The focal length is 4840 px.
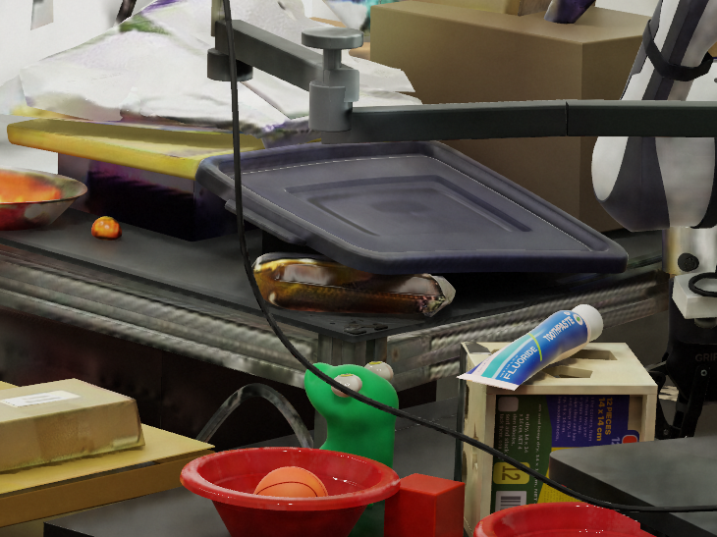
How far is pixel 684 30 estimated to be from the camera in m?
3.777

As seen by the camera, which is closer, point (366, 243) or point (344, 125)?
point (344, 125)

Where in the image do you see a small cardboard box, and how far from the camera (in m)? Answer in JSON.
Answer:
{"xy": [39, 418], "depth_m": 3.961}

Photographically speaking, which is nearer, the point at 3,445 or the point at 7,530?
the point at 3,445

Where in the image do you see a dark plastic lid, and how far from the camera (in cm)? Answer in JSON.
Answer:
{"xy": [314, 193], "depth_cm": 443.8}

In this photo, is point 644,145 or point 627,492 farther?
point 644,145

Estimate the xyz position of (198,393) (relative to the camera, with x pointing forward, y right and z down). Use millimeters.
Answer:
(4623, -153, 119)

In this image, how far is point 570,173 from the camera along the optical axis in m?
4.642

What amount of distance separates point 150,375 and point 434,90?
41.7cm

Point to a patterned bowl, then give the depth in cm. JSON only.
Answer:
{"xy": [9, 208], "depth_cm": 453.0}

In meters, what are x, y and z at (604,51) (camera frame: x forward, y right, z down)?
(4.632, 0.235, -0.208)

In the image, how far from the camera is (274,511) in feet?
12.498

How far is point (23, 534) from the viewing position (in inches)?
175.99

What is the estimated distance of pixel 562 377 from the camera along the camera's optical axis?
3966 mm

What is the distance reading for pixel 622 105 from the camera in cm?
304.1

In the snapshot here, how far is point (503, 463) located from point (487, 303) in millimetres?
546

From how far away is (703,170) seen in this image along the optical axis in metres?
3.852

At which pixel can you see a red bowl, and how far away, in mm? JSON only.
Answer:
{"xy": [219, 473], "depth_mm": 3911}

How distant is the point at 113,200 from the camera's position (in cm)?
462.8

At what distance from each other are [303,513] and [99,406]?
269 mm

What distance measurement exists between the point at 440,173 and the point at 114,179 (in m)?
0.313
